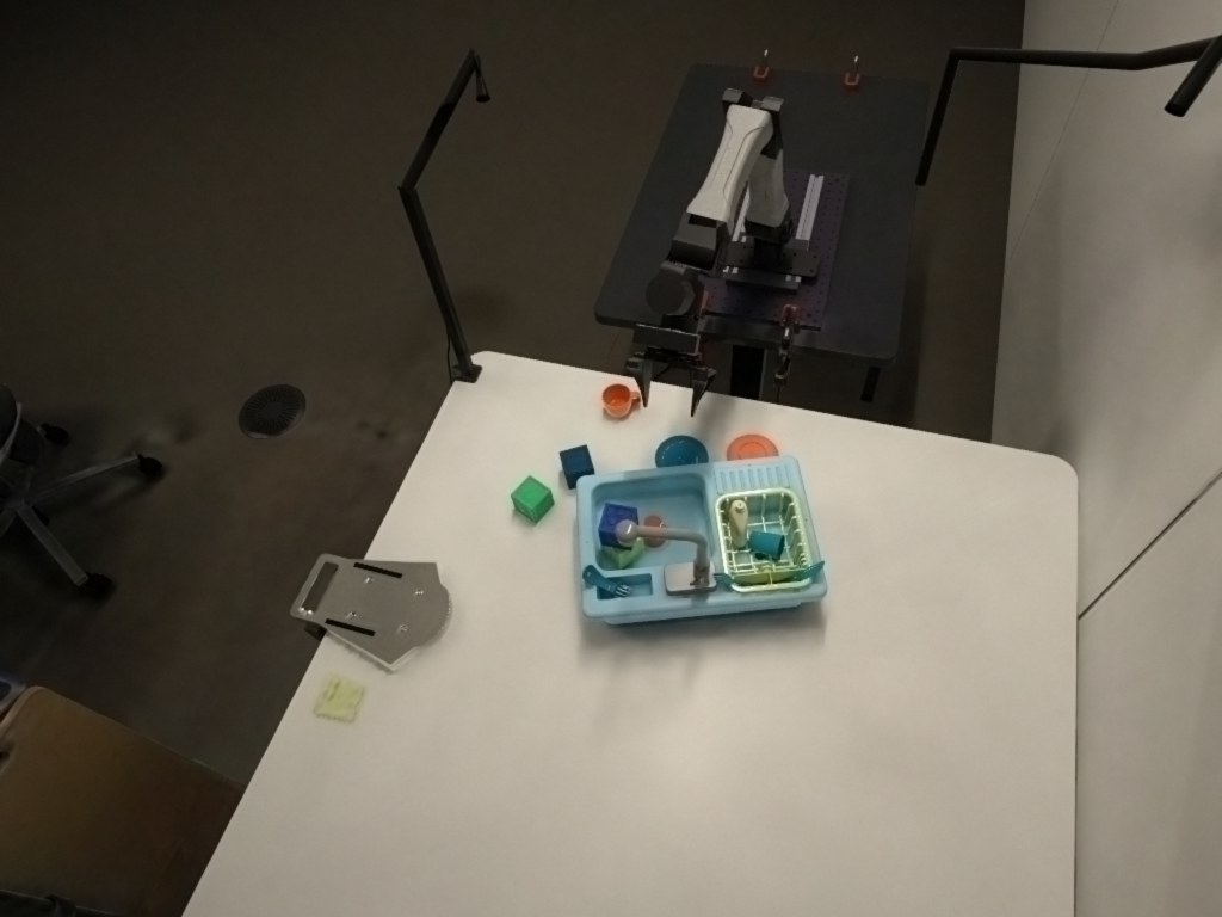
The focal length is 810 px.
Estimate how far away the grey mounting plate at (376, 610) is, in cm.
141.8
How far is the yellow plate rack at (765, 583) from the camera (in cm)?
131.3
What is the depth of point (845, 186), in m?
1.737
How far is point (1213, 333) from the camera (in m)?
1.040
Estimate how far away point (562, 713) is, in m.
1.290
